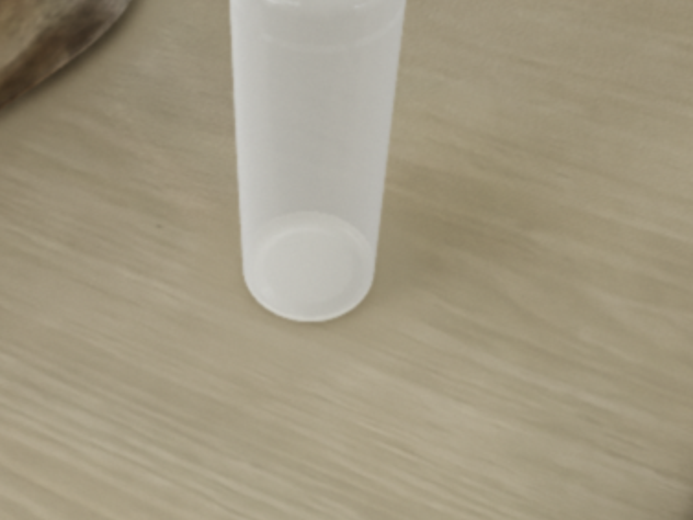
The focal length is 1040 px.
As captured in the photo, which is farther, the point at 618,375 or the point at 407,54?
the point at 407,54

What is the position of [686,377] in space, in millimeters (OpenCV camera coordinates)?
(123, 43, 388)

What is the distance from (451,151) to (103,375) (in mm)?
177

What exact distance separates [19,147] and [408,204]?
0.552ft

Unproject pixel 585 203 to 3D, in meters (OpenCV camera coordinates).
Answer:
(0.098, -0.023, 0.436)

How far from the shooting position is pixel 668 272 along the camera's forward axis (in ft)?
1.367

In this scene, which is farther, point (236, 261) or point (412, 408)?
point (236, 261)

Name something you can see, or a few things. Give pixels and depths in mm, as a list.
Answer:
- white plastic bottle (315,193): 333 mm
- brown wooden utensil (34,19): 476 mm

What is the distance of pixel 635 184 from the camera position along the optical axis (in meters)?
0.444

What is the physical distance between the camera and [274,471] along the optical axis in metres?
0.356

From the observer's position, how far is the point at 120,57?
1.561 ft

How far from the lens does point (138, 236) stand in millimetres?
414

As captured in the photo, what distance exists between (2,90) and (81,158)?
53 millimetres

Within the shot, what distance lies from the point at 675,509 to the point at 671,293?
91mm

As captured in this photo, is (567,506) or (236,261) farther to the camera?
(236,261)

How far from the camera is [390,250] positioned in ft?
1.365

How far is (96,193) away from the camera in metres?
0.426

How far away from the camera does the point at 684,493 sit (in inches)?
14.19
